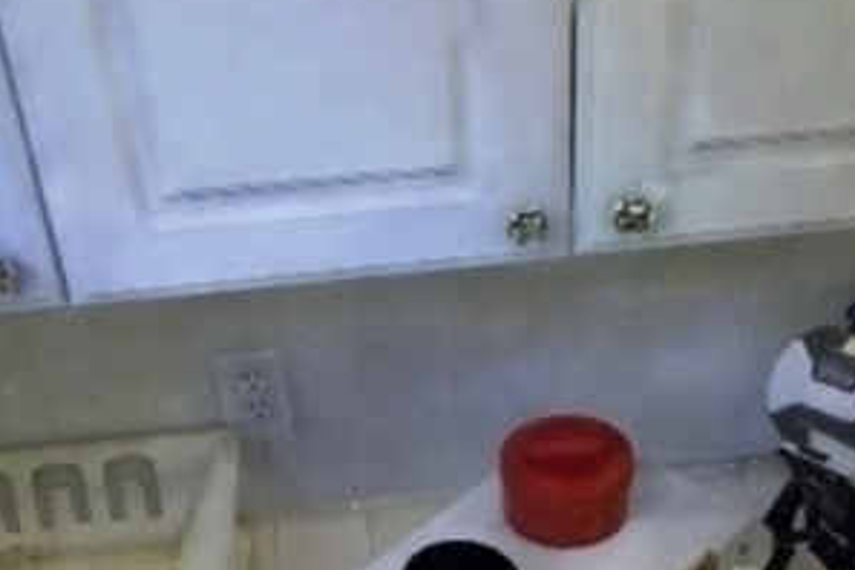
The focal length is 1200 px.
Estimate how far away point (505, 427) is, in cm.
138.9
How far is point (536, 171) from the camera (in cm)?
87.5
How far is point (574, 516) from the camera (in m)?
1.032
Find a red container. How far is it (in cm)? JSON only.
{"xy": [571, 473], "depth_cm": 105.1}
